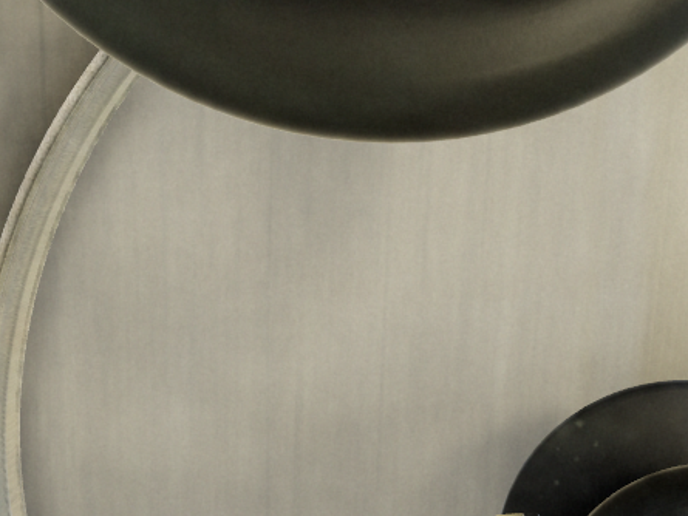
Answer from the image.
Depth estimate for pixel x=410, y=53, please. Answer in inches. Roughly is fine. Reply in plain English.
Its depth is about 3 inches.

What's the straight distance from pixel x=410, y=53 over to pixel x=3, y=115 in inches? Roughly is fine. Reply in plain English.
About 5 inches, straight-line.

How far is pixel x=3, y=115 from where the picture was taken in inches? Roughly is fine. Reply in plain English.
Roughly 8 inches.

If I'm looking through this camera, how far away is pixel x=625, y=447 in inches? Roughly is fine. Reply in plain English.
Roughly 6 inches from the viewpoint.

